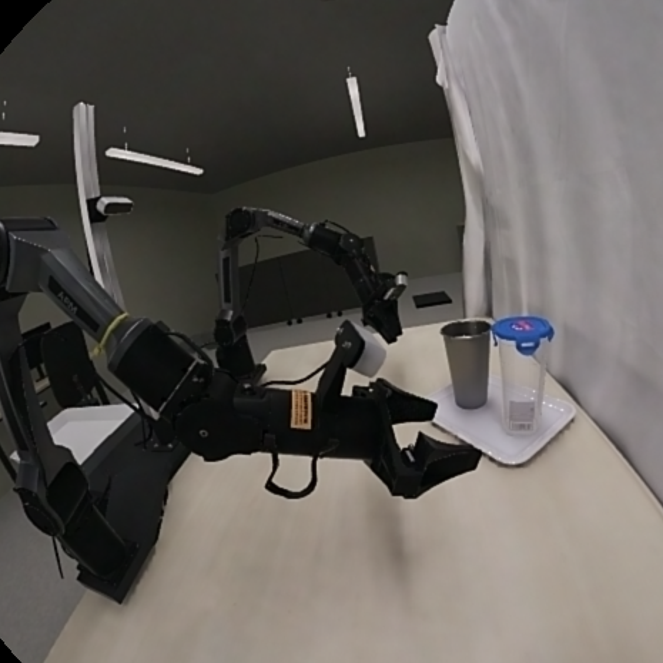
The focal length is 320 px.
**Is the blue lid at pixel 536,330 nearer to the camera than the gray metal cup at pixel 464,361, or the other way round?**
the blue lid

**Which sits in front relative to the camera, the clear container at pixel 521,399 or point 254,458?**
the clear container at pixel 521,399

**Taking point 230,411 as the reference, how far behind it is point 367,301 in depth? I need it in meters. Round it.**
0.41 m

